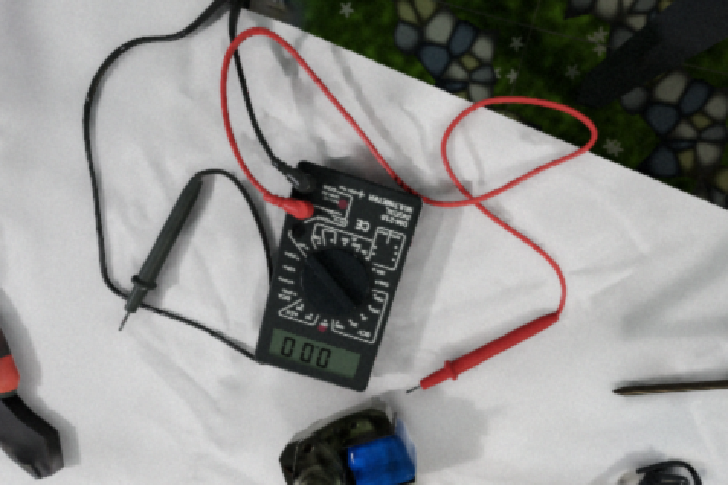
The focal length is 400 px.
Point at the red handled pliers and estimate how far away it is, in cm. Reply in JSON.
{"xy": [32, 444], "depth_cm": 27.1}
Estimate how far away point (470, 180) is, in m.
0.23
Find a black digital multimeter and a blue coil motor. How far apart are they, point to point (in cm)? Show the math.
Black digital multimeter: at (353, 264), depth ≈ 21.8 cm
Blue coil motor: at (342, 438), depth ≈ 23.7 cm
Offset in the image plane ≈ 10.3 cm
Depth offset = 23.7 - 21.8 = 1.9 cm
Straight-line distance = sqrt(offset in the image plane^2 + depth offset^2) = sqrt(10.3^2 + 1.9^2) = 10.5 cm
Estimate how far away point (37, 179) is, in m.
0.24
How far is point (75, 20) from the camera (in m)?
0.22
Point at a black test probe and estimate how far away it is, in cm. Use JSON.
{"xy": [145, 279], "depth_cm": 24.0}
